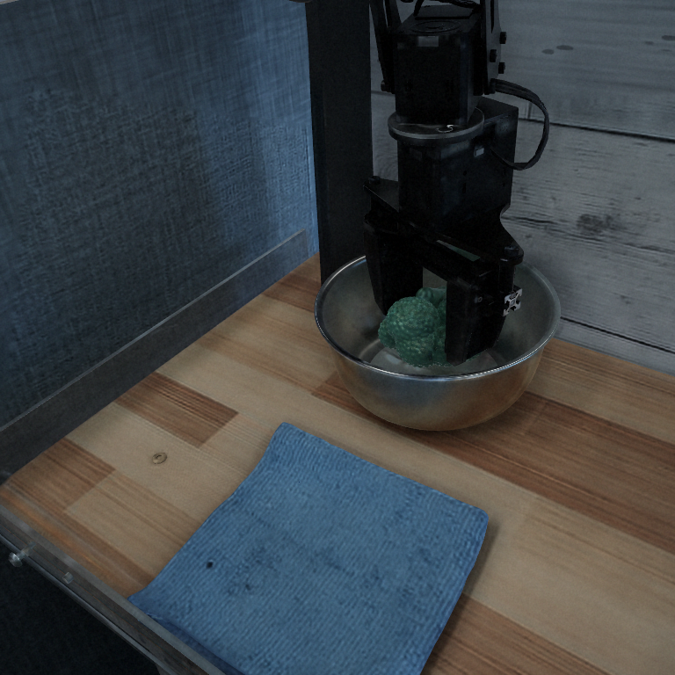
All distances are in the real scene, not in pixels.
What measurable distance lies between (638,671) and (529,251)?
0.206m

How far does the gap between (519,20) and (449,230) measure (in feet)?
0.334

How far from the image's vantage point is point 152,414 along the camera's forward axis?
35.2cm

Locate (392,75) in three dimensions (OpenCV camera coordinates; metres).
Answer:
(0.022, -0.107, 0.274)

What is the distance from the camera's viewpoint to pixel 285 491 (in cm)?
29.5

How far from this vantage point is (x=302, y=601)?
0.825 ft

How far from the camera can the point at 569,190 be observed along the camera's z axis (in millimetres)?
328

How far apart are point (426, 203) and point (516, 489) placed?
131 mm

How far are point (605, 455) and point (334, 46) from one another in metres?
0.231

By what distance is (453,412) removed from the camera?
304 millimetres

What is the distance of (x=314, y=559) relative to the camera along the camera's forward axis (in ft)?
0.872

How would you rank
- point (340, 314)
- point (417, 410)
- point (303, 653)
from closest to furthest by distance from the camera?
point (303, 653) → point (417, 410) → point (340, 314)

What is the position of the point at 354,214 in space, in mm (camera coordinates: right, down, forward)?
(10, -72, 391)

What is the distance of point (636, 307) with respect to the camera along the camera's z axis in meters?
0.339

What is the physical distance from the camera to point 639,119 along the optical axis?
11.50 inches

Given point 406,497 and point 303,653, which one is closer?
point 303,653

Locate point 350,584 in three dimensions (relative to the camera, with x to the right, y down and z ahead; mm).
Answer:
(5, 94, 256)

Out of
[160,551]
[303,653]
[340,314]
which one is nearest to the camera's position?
[303,653]

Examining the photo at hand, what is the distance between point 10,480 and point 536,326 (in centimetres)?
27.1

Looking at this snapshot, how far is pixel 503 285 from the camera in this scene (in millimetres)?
278

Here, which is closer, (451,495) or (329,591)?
(329,591)
